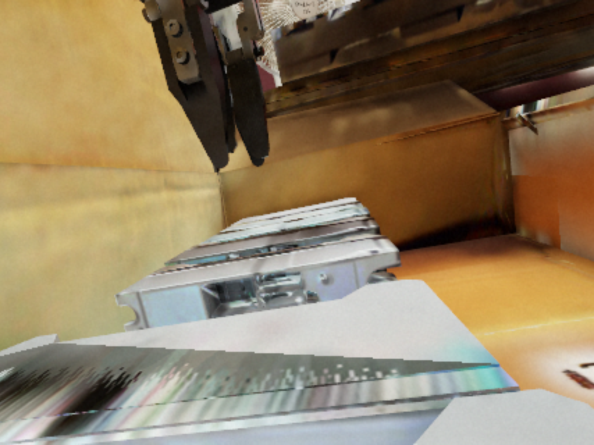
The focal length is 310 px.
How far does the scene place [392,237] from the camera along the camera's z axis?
35.7 centimetres

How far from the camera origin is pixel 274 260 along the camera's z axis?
0.153 metres

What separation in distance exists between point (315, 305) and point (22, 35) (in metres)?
0.172

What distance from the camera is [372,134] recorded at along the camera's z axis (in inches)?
14.01

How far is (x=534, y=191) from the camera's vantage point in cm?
29.9

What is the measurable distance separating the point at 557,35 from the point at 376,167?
270 mm

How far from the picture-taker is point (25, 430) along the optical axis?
5.3cm

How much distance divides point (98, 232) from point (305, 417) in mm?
156

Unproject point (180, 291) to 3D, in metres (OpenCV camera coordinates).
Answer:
(-0.055, 0.032, 0.142)

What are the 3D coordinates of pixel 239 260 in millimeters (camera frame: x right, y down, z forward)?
(-31, 21, 166)

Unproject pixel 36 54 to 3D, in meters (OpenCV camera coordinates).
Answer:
(-0.121, -0.078, 0.137)

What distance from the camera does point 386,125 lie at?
360 millimetres

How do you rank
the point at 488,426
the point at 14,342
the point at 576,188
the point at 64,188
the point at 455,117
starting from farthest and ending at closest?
the point at 455,117, the point at 576,188, the point at 64,188, the point at 14,342, the point at 488,426

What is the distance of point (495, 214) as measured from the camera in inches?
13.42

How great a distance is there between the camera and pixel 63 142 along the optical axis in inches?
5.67

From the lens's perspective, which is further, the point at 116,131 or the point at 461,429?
the point at 116,131

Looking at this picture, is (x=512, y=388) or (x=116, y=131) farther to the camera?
(x=116, y=131)

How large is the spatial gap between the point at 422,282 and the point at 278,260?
80 millimetres

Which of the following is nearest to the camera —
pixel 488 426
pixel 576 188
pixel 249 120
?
pixel 488 426

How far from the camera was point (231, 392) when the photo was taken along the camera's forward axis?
0.173 feet

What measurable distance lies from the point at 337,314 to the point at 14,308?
0.411ft

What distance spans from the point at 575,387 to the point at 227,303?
0.508 ft

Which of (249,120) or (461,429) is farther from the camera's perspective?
(249,120)
